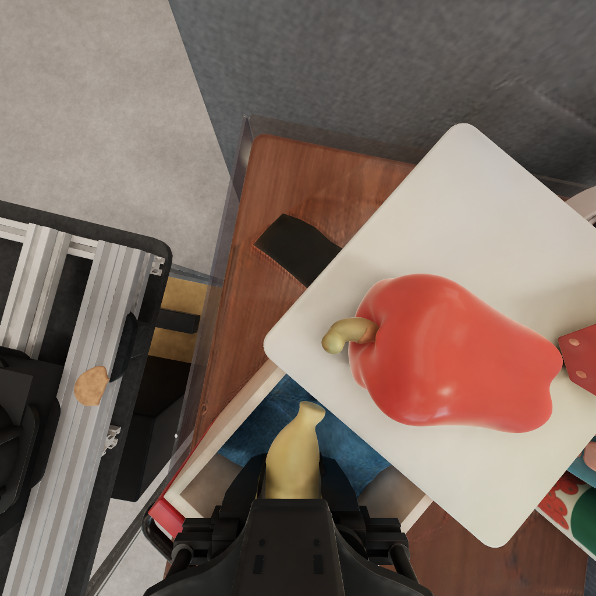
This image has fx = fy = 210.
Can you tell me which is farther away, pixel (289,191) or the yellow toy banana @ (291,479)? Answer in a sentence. Of pixel (289,191) and the yellow toy banana @ (291,479), the one with the larger depth is pixel (289,191).
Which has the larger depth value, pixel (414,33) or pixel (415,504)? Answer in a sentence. Of pixel (414,33) and pixel (415,504), the camera is farther from pixel (414,33).
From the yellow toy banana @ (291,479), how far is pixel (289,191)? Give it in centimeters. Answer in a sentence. The distance from the yellow toy banana @ (291,479) to pixel (289,191) is 22.1 cm.
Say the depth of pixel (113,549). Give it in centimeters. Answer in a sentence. The distance between the lens and pixel (113,549) is 33.9 cm.
